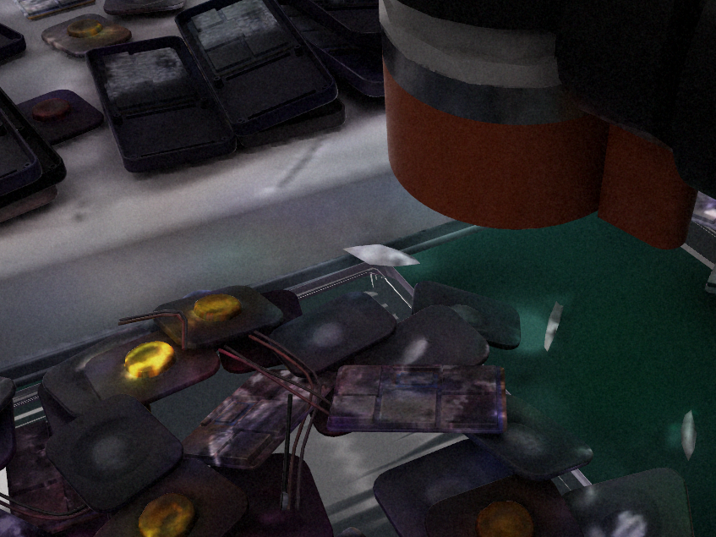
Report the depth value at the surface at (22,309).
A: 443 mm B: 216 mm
A
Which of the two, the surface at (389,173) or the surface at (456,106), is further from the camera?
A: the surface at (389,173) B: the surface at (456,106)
A
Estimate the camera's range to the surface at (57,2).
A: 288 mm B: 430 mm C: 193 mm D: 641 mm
D
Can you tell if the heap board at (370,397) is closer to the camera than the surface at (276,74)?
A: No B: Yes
B
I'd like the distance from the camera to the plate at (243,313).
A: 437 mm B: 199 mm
A
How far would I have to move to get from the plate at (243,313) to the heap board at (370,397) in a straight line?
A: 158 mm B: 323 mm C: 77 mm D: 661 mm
C
